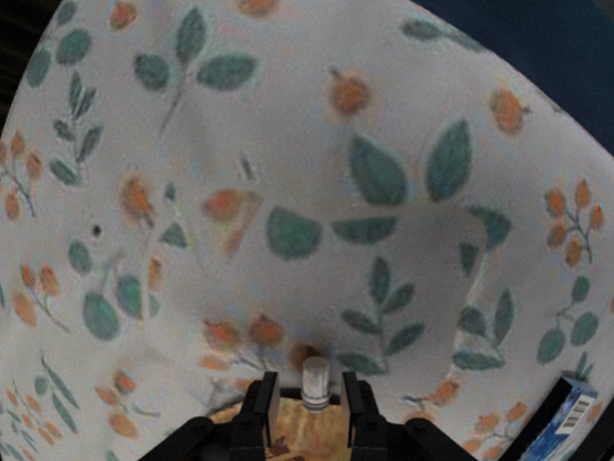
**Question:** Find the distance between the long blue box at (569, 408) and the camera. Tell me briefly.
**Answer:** Somewhere near 16.0 centimeters.

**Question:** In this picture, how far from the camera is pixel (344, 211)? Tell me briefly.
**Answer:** I'd say 16.5 centimeters.

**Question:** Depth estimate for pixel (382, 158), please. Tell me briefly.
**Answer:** Maybe 16.1 centimeters.

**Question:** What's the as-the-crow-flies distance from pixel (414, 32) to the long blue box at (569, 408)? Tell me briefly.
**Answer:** They're about 29.5 centimeters apart.

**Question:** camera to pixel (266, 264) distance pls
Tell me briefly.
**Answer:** The camera is 16.9 centimeters from pixel (266, 264).

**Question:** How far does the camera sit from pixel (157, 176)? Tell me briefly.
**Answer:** The depth is 16.5 centimeters.

